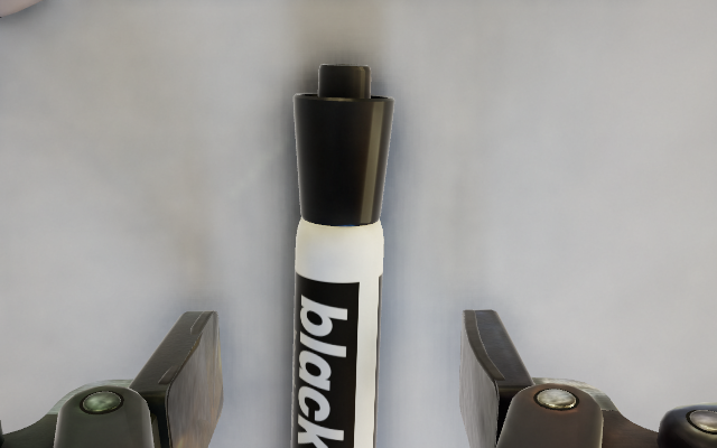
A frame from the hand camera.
the point at (x=304, y=280) distance from viewpoint = 13.5 centimeters
the point at (x=624, y=62) depth = 14.2 centimeters
depth at the point at (x=505, y=168) = 14.6 centimeters
sensor-to-point at (x=146, y=0) distance = 13.7 centimeters
distance from the point at (x=75, y=248) to the point at (x=146, y=0) = 5.3 centimeters
depth reading for the point at (x=593, y=128) = 14.5 centimeters
3D dist the point at (x=304, y=280) to the point at (x=624, y=62) = 7.7 centimeters
